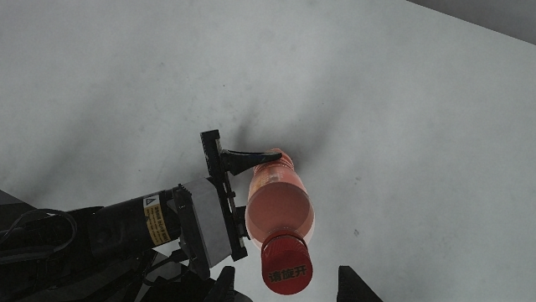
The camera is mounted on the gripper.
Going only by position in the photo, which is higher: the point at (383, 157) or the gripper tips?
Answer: The point at (383, 157)
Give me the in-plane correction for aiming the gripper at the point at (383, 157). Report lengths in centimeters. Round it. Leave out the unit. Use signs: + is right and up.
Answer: +18, +0
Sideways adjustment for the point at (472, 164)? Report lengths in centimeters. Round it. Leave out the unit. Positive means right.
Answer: +33
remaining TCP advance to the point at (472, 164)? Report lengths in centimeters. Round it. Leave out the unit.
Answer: 25
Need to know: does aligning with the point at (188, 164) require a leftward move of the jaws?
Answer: Yes
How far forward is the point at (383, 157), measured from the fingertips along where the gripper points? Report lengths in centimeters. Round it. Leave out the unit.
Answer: 26
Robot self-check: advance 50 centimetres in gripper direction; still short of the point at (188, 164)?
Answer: No
